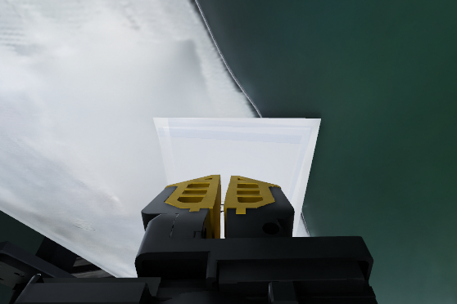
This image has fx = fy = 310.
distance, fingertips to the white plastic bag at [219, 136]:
5.5 centimeters
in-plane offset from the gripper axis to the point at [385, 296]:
23.5 centimeters to the right; 32.8 centimeters down
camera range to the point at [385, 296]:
47.8 centimeters
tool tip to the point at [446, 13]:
15.8 centimeters
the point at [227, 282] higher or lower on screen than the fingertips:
lower
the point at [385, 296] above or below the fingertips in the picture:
below
